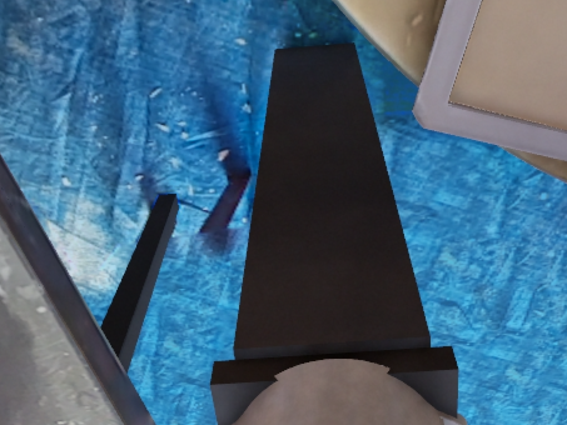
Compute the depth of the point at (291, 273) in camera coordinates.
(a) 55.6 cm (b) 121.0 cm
(a) 55.6 cm
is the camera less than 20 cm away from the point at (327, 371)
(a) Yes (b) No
(b) No
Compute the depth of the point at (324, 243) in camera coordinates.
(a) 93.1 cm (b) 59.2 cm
(b) 59.2 cm
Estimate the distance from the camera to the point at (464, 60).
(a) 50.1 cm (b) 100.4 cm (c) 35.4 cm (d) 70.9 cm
(c) 35.4 cm
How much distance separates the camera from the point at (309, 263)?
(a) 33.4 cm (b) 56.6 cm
(b) 56.6 cm
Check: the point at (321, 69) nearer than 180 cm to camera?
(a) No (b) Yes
(b) Yes
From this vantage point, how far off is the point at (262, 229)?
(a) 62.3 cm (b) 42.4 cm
(a) 62.3 cm
